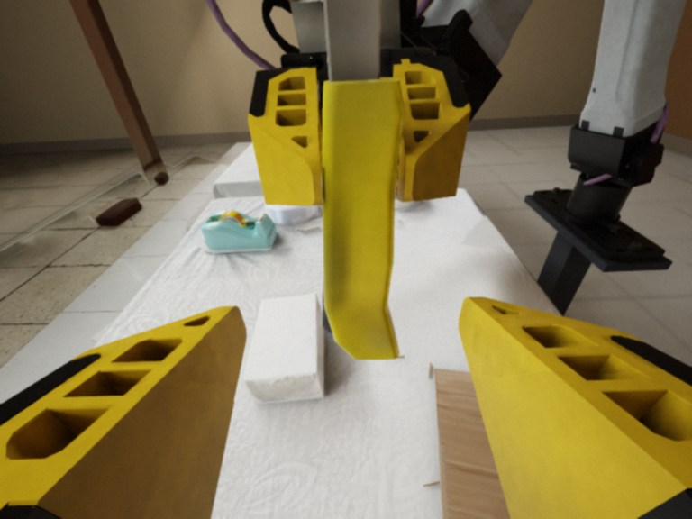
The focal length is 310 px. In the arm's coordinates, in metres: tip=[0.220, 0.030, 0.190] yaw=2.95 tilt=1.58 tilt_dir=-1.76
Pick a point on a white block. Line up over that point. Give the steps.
White block: at (269, 376)
Spot straight below the gripper: (361, 507)
Error right in the image ≈ -0.071 m
Error up in the image ≈ 0.078 m
Image right, in the arm's axes = (cos(yaw), sin(yaw)) = (cos(2.95), sin(2.95)) = (-0.982, 0.190)
Image up, in the arm's axes = (-sin(yaw), cos(yaw)) = (-0.190, -0.982)
Move = error right · image right + error up · image up = -0.071 · (-0.982, 0.190) + 0.078 · (-0.190, -0.982) = (0.055, -0.090) m
Target = tip + move = (0.220, 0.030) + (0.055, -0.090) = (0.275, -0.060) m
Length of the move = √(0.055² + (-0.090)²) = 0.105 m
Lined up before the move (within 0.02 m)? 0.105 ≥ 0.02, so no
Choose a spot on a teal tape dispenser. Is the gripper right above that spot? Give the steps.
Teal tape dispenser: at (223, 234)
Spot straight below the gripper: (361, 507)
Error right in the image ≈ -0.191 m
Error up in the image ≈ 0.327 m
Image right, in the arm's axes = (cos(yaw), sin(yaw)) = (cos(2.95), sin(2.95)) = (-0.982, 0.190)
Image up, in the arm's axes = (-sin(yaw), cos(yaw)) = (-0.190, -0.982)
Move = error right · image right + error up · image up = -0.191 · (-0.982, 0.190) + 0.327 · (-0.190, -0.982) = (0.125, -0.357) m
Target = tip + move = (0.220, 0.030) + (0.125, -0.357) = (0.345, -0.327) m
Length of the move = √(0.125² + (-0.357)²) = 0.378 m
Lined up (within 0.02 m)? 0.378 ≥ 0.02, so no
